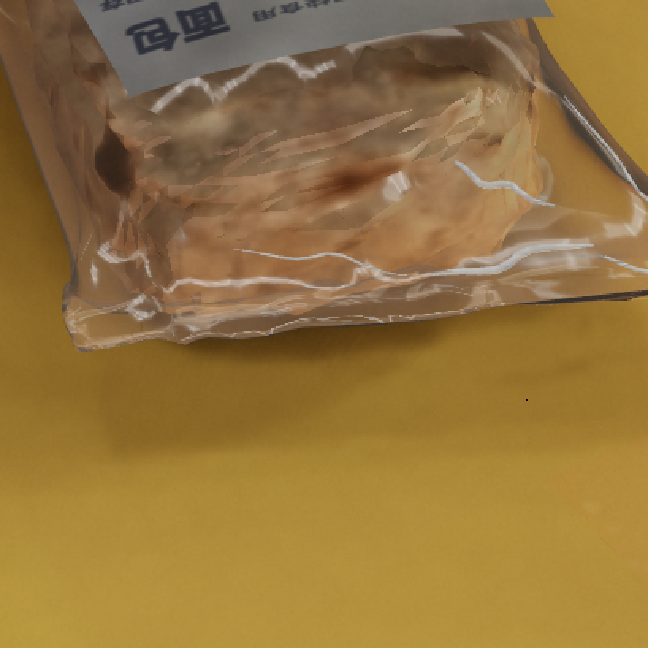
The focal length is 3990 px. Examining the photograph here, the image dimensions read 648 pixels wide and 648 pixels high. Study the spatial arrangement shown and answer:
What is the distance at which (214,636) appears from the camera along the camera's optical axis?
0.55 m

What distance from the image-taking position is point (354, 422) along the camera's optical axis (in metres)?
0.59

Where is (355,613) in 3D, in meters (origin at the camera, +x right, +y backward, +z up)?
(0.004, -0.556, -0.040)

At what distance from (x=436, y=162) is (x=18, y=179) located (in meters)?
0.08

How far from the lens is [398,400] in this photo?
1.936ft

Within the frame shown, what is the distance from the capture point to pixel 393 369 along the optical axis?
59.5 cm

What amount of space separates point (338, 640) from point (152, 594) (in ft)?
0.09

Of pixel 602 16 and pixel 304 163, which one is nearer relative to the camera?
pixel 304 163

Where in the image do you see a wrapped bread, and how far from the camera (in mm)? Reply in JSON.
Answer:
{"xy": [349, 22], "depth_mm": 587}

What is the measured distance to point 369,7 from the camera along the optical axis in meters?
0.59

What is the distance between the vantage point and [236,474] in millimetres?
579

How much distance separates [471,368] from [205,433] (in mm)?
42

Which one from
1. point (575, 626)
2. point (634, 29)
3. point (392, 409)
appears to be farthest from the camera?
point (634, 29)

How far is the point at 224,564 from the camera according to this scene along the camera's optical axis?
56.4cm

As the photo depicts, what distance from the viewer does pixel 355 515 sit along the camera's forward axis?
1.874 feet

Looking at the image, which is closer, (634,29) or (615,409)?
(615,409)

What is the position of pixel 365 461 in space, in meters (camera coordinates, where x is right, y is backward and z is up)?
(0.006, -0.580, -0.020)

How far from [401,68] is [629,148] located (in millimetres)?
60
